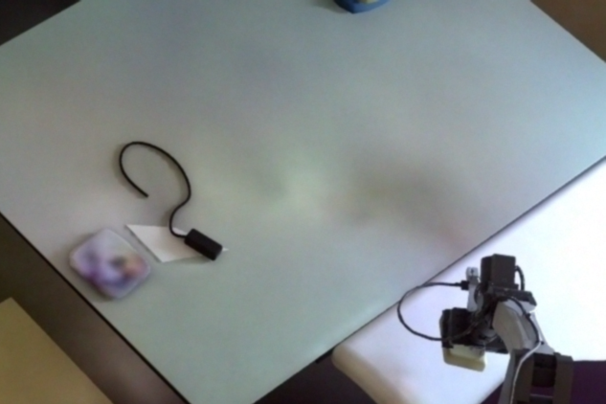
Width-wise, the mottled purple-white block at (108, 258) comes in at 0.13 m.
